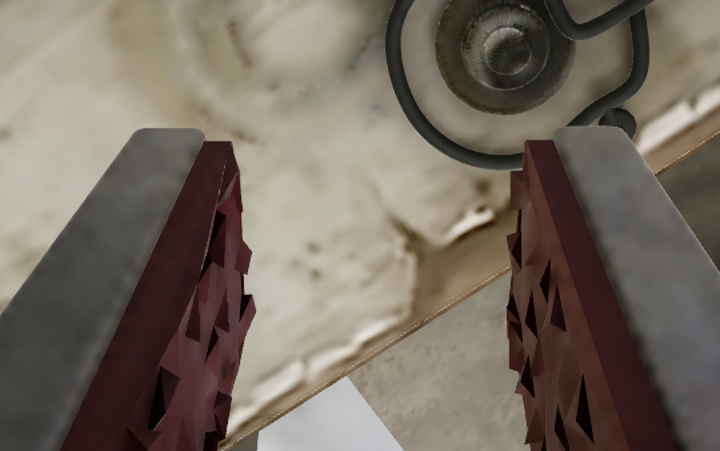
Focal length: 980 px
Question: Is it the case that pixel (220, 24) is closer to the camera than pixel (591, 412)?
Answer: No.

Question: What distance is the thin rubber ring seal at (402, 4) from the camera at?
Answer: The depth is 0.151 m.

Question: depth of pixel (51, 40)
Answer: It's roughly 0.161 m from the lens.

Question: Estimate how far from the lens pixel (271, 335) is.
Answer: I'd say 0.173 m.

Question: What depth would a depth sensor at the camera report for pixel (143, 80)?
Answer: I'd estimate 0.162 m.

Question: Estimate the distance that separates the thin rubber ring seal at (402, 4) and pixel (591, 412).
Answer: roughly 0.113 m

